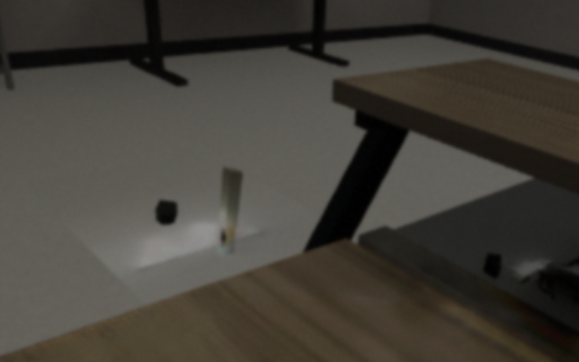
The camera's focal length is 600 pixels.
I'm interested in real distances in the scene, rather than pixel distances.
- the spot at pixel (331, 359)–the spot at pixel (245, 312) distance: 2.9 inches
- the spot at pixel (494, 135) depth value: 13.3 inches
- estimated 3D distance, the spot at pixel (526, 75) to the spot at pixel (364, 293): 8.9 inches
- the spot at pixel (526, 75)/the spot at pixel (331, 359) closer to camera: the spot at pixel (331, 359)
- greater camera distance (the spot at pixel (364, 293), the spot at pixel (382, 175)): the spot at pixel (382, 175)
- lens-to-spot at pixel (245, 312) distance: 15.8 inches
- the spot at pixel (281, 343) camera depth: 14.5 inches
